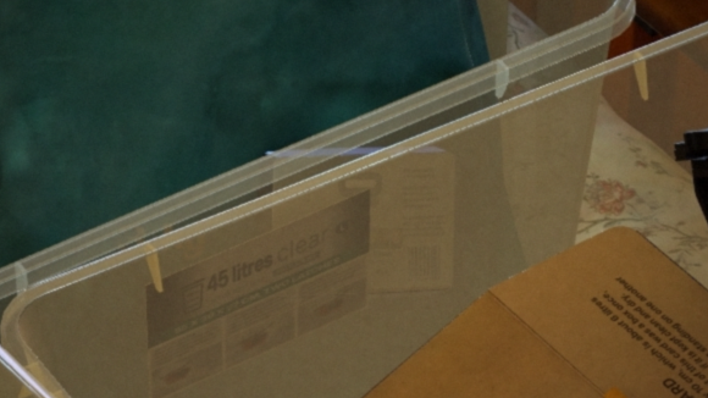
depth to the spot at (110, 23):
2.25 meters
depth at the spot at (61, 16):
2.26 meters
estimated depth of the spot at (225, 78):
2.24 meters
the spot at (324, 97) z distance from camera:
2.29 meters
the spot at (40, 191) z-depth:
2.22 meters
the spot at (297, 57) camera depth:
2.27 meters
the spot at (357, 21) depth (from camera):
2.30 meters
